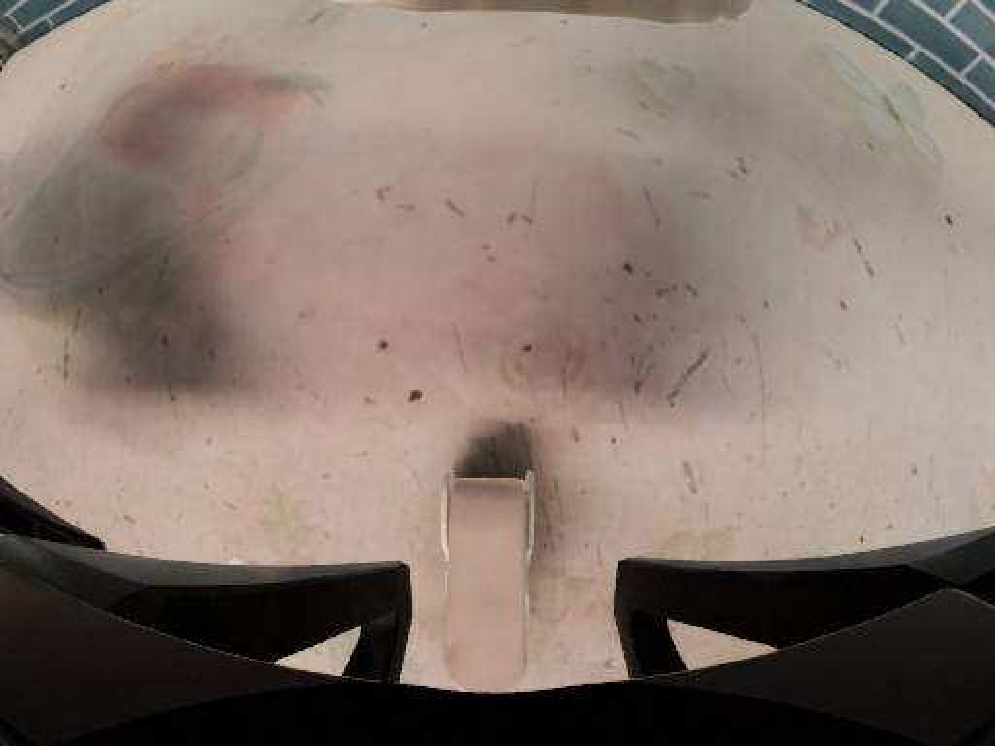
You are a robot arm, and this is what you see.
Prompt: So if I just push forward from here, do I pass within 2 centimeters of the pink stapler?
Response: Yes

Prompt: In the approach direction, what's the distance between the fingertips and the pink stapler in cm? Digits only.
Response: 2

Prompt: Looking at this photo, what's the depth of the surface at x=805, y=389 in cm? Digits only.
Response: 16

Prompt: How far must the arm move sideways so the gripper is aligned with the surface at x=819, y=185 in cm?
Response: 16 to the right

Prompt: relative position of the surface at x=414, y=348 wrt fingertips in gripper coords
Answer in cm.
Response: 3 to the left / 5 up / 7 forward

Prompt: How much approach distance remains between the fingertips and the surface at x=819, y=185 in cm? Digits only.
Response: 9

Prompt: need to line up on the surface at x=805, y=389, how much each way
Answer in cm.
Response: 12 to the right / 4 up

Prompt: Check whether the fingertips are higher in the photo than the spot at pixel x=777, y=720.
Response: Yes

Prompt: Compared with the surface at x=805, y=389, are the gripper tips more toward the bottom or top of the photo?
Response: Bottom

